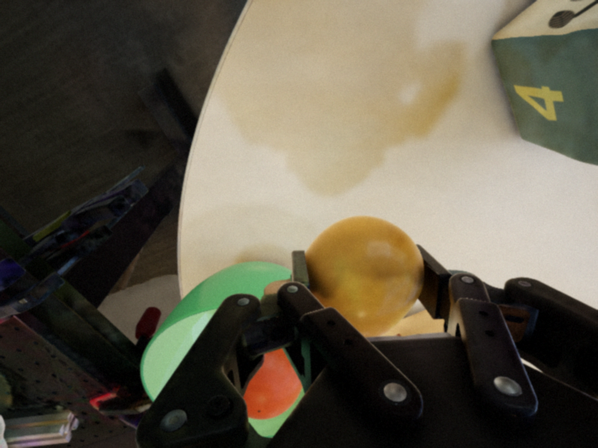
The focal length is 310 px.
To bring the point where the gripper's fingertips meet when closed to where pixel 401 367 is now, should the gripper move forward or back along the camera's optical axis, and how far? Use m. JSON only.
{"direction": "back", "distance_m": 0.087}

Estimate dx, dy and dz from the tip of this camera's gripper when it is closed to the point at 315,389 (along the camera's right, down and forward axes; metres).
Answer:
(-0.026, 0.021, -0.092)

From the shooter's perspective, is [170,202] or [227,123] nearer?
[227,123]

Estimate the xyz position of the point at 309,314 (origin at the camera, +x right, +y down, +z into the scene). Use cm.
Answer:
(0.3, 2.8, 9.7)

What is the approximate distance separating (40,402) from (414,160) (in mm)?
531

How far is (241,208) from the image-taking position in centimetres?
25.0

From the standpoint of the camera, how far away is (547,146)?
198 millimetres

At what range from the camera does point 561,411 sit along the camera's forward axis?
2.76 inches

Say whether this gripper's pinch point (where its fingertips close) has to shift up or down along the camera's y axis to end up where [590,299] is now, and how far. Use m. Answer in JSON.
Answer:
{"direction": "down", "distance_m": 0.056}

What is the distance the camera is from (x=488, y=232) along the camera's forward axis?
270mm

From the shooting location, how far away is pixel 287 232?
263 mm

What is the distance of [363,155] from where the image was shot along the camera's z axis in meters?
0.232

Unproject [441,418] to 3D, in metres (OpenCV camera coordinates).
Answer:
(0.032, 0.043, 0.069)

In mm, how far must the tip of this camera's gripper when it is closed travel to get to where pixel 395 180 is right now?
101

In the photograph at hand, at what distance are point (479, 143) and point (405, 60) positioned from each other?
85mm

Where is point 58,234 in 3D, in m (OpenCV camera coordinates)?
(-0.264, 0.012, 0.342)

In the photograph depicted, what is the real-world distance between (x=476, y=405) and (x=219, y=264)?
23.4 centimetres

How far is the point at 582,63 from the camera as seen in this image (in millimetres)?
141

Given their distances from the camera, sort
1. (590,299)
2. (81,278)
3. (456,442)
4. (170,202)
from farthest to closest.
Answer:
(170,202)
(81,278)
(590,299)
(456,442)

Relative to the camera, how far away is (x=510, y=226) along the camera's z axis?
0.268 m

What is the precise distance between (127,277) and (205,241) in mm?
1247

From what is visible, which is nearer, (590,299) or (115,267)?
(590,299)

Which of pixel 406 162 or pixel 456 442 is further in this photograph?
pixel 406 162

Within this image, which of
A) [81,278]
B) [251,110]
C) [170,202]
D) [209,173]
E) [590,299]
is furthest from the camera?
[170,202]

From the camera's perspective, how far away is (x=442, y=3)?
187mm

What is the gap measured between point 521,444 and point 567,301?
0.209 ft
